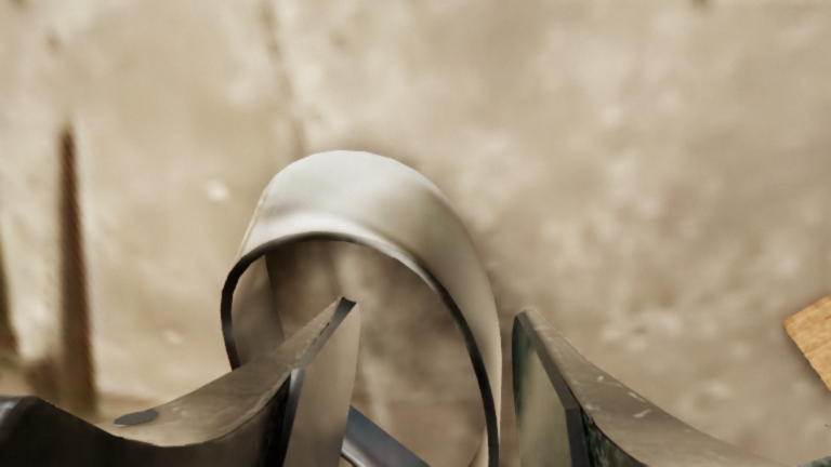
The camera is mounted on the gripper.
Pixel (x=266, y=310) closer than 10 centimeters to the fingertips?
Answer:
Yes
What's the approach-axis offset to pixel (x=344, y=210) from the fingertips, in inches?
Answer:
0.2 inches
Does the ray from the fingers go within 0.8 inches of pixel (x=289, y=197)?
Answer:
No
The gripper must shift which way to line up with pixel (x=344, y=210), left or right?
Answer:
Left
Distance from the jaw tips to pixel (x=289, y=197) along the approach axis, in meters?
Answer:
0.012 meters
